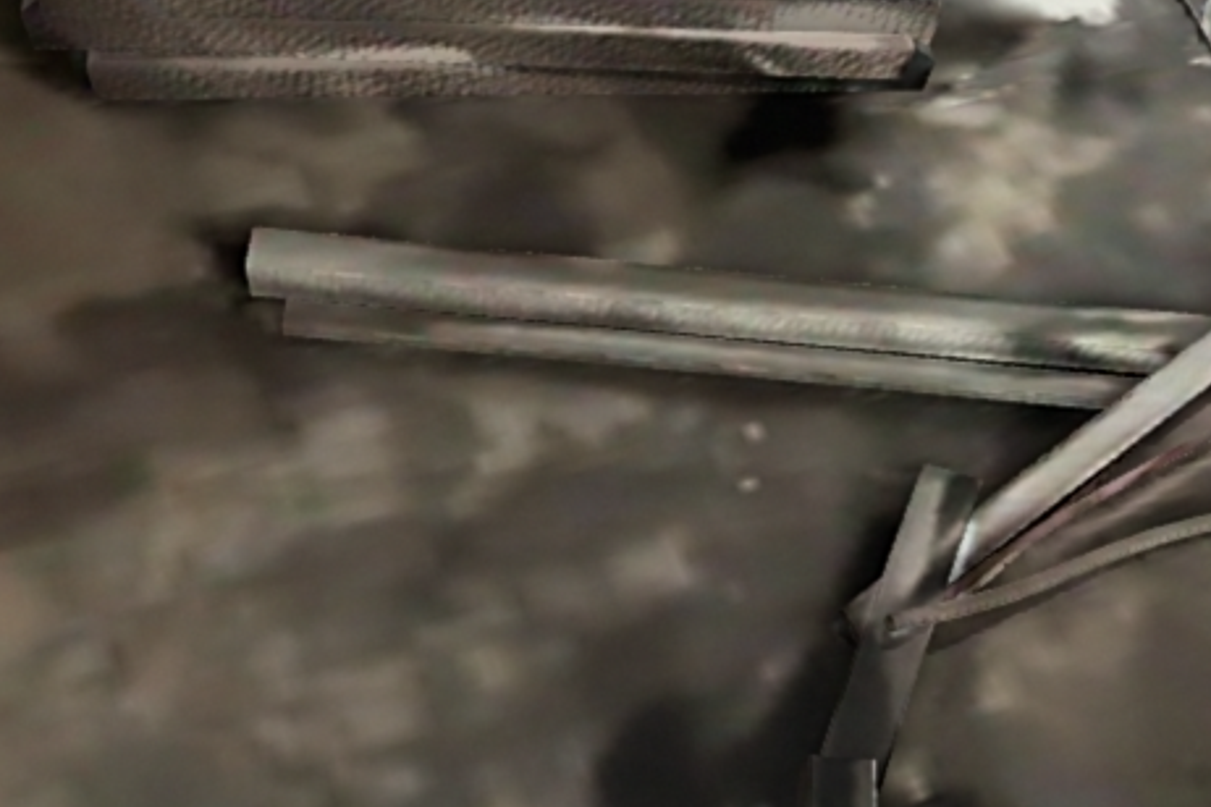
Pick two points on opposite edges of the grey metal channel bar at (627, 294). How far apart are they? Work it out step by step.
Real size ≈ 31.0 cm
Edges: (246, 260), (1189, 346)
Apparent size = √((1189 − 246)² + (346 − 260)²) = 947 px
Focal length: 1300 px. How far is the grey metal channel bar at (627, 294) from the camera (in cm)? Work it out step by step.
Depth = focal length × real size ÷ apparent size = 1300 × 31.0 ÷ 947 = 42.6 cm
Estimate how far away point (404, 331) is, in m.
0.413
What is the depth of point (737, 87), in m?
0.474
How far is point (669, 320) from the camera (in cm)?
42.6
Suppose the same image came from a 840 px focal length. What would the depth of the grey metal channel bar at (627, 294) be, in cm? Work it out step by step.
Depth = focal length × real size ÷ apparent size = 840 × 31.0 ÷ 947 = 27.5 cm
